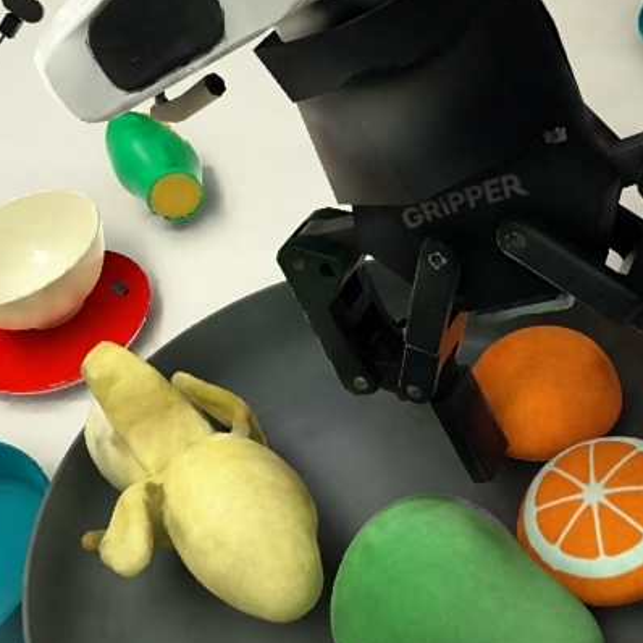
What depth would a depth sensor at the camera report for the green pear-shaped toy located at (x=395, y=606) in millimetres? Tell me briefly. Somewhere near 319 mm.
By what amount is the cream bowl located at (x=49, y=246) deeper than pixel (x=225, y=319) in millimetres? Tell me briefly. Estimated 91 mm.
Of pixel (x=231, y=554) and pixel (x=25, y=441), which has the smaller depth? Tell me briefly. Pixel (x=231, y=554), I think.
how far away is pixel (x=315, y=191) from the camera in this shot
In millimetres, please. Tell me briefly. Depth: 571 mm.
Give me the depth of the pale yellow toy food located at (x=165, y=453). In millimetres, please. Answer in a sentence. That's 383 mm.
